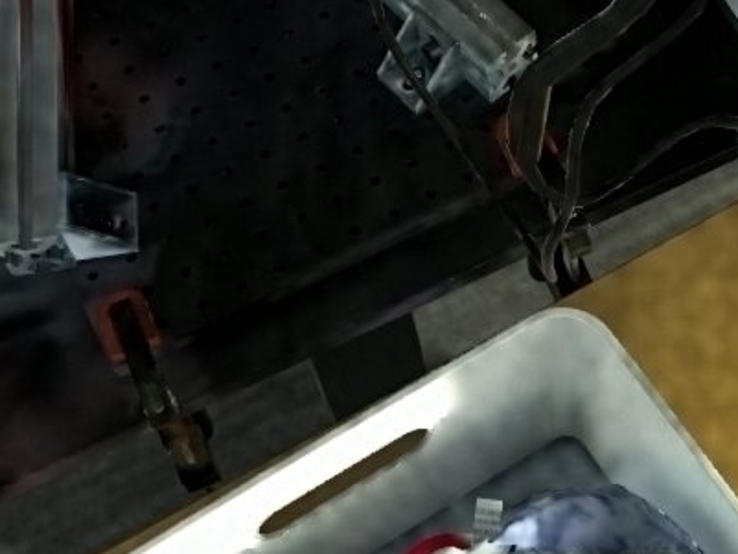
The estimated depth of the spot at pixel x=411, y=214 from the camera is 1018 millimeters.
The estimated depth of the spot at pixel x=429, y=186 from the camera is 1025 millimeters.
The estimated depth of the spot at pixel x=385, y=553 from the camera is 948 millimeters.
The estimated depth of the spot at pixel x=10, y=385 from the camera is 1015 millimeters.
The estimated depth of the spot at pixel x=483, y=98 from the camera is 1050 millimeters.
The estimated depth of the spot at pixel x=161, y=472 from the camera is 1809 millimeters.
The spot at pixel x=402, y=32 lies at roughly 1044 millimeters from the camera.
